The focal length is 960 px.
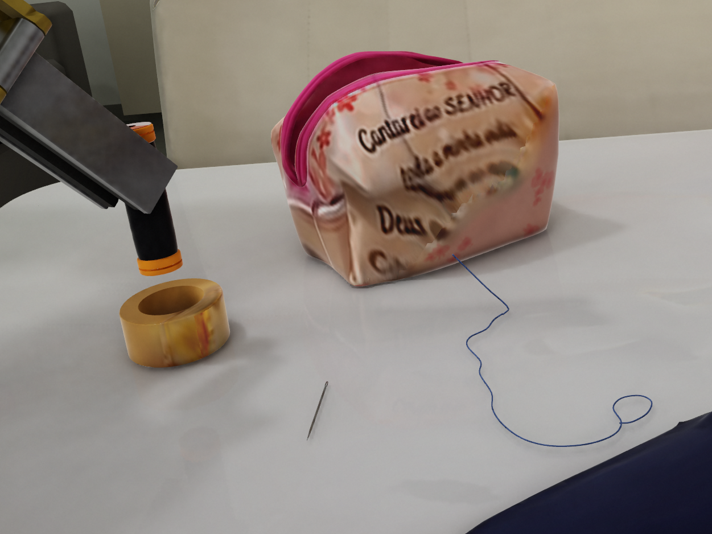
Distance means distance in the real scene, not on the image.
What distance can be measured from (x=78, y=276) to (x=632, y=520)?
1.136 feet

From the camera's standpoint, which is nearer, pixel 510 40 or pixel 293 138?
pixel 293 138

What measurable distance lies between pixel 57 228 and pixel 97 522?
1.020 feet

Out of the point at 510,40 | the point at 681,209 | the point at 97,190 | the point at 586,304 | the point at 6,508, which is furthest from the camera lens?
the point at 510,40

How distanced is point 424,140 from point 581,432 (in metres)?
0.16

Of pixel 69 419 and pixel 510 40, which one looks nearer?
pixel 69 419

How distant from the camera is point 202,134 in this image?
2.298 ft

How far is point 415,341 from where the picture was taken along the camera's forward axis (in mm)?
391

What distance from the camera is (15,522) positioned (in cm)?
31.0

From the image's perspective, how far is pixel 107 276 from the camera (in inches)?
19.56

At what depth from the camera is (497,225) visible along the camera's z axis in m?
0.45

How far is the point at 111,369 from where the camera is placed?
400mm

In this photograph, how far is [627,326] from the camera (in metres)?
0.38

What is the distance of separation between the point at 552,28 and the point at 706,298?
0.34 m

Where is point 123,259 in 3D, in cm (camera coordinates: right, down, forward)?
(-12.6, -0.4, 51.7)

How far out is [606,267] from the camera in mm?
434

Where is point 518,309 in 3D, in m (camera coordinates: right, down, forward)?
(0.069, 0.018, 0.406)

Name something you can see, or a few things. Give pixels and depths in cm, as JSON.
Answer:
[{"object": "pink pouch", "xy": [396, 120], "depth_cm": 42.1}, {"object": "yellowish roll", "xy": [165, 324], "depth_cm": 38.7}]
